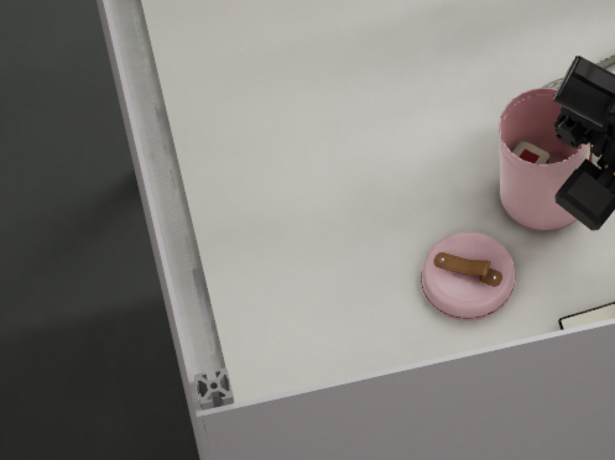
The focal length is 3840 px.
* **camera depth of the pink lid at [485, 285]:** 4.46 m
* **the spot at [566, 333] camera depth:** 3.41 m
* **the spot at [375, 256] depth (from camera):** 4.51 m
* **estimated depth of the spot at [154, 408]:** 5.28 m
